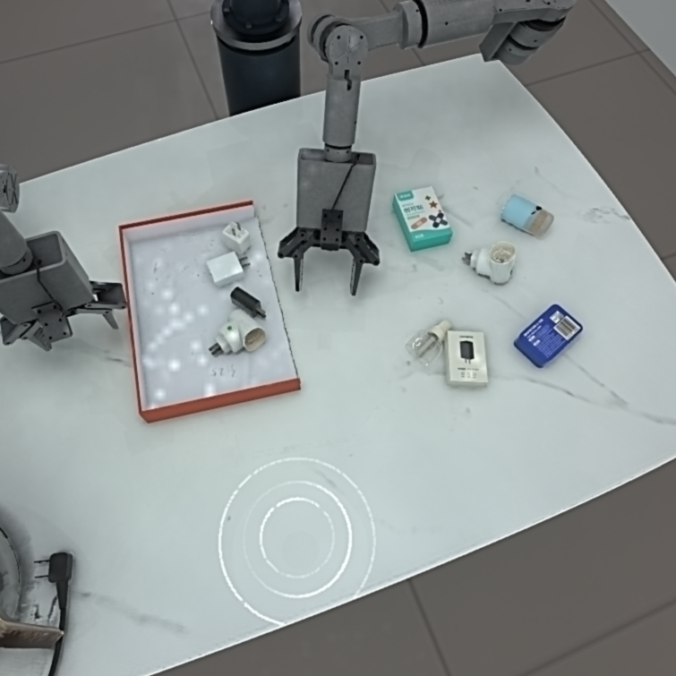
Operator: How far off is the spot at pixel (519,372) from whoever took this picture?
Robot: 861 mm.
Operator: What is the distance between the teal white bandage box near (426,209) and the spot at pixel (245,16), measured point to point?
Robot: 455 mm.
Operator: what is distance of the white charger packaging box near (466,370) to the camera
Robot: 833 mm.
Operator: How much distance separates the camera from the clear repellent liquid bottle near (423,340)?
Robot: 844 mm.
Operator: What is the depth value of the spot at pixel (556,399)?
Robot: 847 mm.
